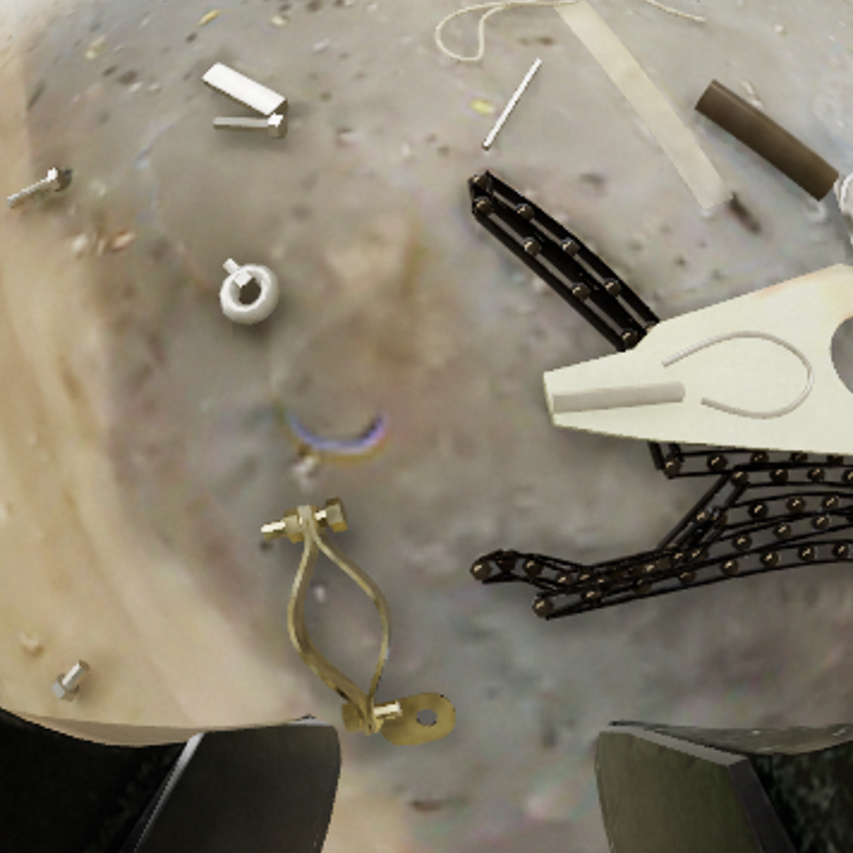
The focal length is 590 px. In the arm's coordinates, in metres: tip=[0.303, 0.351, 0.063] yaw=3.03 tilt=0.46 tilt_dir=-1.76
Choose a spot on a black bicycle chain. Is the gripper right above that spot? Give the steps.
Black bicycle chain: pixel (652, 566)
Where the gripper would land: (458, 647)
Error right in the image ~ 0.053 m
Error up in the image ~ 0.023 m
Image right, in the arm's axes = (cos(yaw), sin(yaw)) = (cos(3.03), sin(3.03)) = (-0.994, 0.111)
Image up, in the arm's axes = (-sin(yaw), cos(yaw)) = (-0.111, -0.994)
Move = error right * image right + error up * image up = 0.053 * (-0.994, 0.111) + 0.023 * (-0.111, -0.994) = (-0.055, -0.017) m
Goal = tip + move = (0.303, 0.351) + (-0.055, -0.017) = (0.248, 0.334) m
Distance to move = sqrt((-0.055)**2 + (-0.017)**2) = 0.058 m
Lined up (within 0.02 m)? 0.058 >= 0.02, so no
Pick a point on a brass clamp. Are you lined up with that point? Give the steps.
Brass clamp: pixel (365, 708)
Where the gripper would land: (458, 647)
Error right in the image ~ -0.025 m
Error up in the image ~ -0.016 m
Image right, in the arm's axes = (cos(yaw), sin(yaw)) = (cos(3.03), sin(3.03)) = (-0.994, 0.111)
Image up, in the arm's axes = (-sin(yaw), cos(yaw)) = (-0.111, -0.994)
Move = error right * image right + error up * image up = -0.025 * (-0.994, 0.111) + (-0.016) * (-0.111, -0.994) = (0.027, 0.013) m
Goal = tip + move = (0.303, 0.351) + (0.027, 0.013) = (0.330, 0.364) m
Distance to move = sqrt(0.027**2 + 0.013**2) = 0.030 m
Lined up (within 0.02 m)? 0.030 >= 0.02, so no
